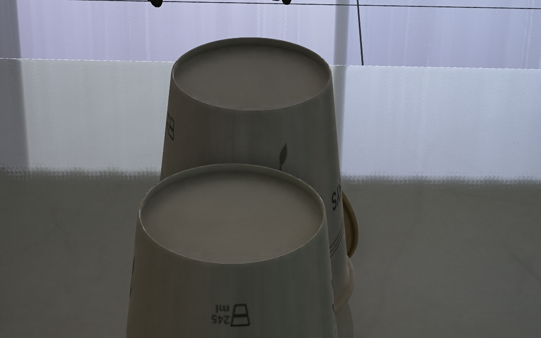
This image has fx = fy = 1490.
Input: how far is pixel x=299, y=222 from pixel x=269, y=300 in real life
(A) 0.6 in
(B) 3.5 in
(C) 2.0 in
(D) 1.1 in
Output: D
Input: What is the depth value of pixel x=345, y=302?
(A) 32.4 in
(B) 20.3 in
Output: B
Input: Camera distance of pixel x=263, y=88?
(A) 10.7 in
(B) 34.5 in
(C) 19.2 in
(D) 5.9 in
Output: C
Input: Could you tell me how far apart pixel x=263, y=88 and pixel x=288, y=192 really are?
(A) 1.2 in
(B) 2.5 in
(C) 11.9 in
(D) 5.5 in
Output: B
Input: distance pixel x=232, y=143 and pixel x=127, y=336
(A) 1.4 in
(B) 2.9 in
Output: B
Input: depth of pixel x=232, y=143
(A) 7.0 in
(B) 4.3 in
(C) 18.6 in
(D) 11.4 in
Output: C
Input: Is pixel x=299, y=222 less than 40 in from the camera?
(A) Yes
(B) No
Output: A
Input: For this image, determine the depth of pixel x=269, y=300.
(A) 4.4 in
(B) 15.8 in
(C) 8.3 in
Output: B
